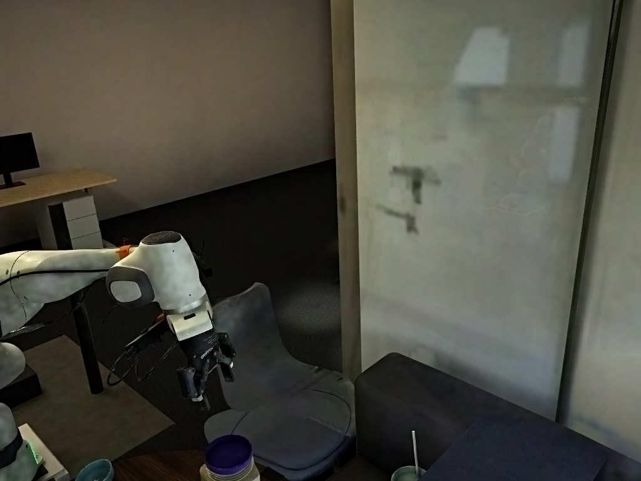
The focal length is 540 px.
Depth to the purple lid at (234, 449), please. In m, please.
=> 1.08 meters
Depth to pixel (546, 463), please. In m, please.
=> 1.61 meters
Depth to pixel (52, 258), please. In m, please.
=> 1.08 meters
